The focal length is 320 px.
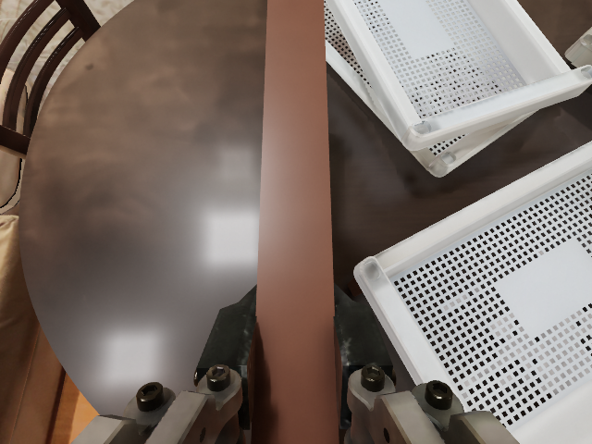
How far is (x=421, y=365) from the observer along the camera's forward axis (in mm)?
365

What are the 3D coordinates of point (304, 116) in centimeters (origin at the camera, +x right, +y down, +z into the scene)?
(0.3, -4.0, 12.1)

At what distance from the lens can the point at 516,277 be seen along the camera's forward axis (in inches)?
18.33

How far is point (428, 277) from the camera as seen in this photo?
465 millimetres

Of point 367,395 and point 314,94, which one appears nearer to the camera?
point 367,395

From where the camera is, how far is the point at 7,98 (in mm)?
619

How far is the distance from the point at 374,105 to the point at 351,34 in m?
0.119

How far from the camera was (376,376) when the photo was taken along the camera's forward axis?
7.1 cm

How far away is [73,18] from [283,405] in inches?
36.56

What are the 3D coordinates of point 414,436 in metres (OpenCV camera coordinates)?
(0.019, 0.034, 0.052)

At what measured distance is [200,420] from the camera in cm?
5.7

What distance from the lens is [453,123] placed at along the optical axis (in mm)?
446

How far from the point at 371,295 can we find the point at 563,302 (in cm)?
29.0

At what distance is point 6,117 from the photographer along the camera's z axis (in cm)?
60.5

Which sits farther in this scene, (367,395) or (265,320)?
(265,320)

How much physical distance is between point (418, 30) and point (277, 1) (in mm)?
566

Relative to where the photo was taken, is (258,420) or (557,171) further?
(557,171)
